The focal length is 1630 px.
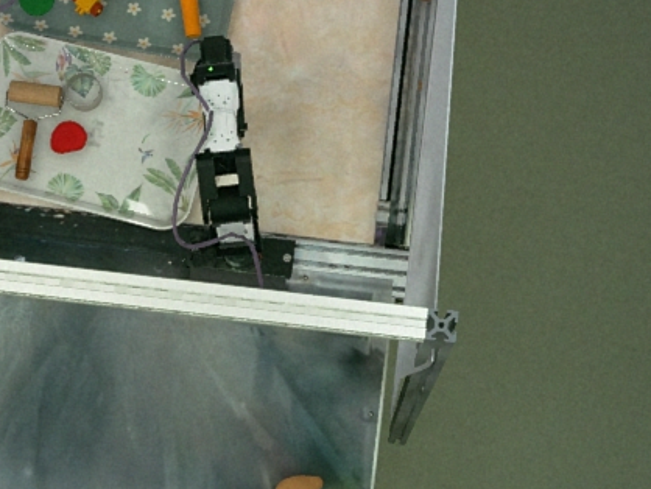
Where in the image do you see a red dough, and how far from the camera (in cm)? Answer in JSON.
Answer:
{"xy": [63, 142], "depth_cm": 310.3}

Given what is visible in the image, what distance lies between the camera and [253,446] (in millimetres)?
3005

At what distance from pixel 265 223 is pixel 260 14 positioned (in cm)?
41.7

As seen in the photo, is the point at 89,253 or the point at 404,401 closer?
the point at 404,401

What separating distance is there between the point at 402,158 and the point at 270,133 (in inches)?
10.36

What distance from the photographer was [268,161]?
10.228 feet

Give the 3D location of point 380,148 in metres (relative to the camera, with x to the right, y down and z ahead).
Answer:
(0.106, -0.183, 3.120)

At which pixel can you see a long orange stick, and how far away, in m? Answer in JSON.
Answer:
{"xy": [192, 16], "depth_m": 3.140}

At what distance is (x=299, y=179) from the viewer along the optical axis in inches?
122.43

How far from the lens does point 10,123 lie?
313.3 cm

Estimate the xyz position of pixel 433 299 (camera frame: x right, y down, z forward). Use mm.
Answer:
(148, 76, 2235)

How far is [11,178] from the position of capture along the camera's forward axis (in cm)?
311.2

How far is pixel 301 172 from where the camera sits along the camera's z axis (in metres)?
3.113

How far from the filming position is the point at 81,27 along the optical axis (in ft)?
10.401

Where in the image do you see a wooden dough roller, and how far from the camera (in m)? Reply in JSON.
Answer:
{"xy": [41, 95], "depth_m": 3.102}

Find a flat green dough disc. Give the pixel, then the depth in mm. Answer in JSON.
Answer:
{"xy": [35, 2], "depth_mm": 3177}

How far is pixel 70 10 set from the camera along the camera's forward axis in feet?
10.424

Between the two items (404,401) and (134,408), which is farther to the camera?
(134,408)

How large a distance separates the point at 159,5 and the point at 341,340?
0.749m

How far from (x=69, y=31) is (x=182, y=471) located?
879mm
